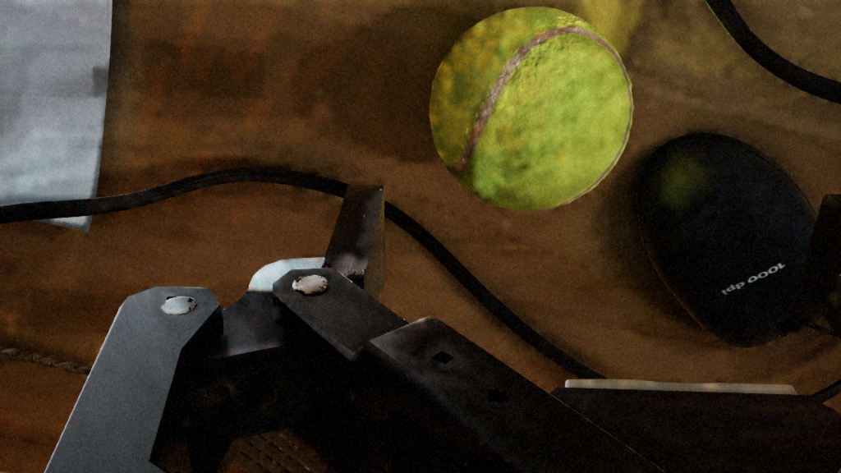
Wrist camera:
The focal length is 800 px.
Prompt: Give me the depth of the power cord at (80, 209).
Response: 288 mm

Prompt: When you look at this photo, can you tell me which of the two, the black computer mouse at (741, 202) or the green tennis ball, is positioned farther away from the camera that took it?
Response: the black computer mouse

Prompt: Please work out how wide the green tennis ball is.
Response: 60 mm

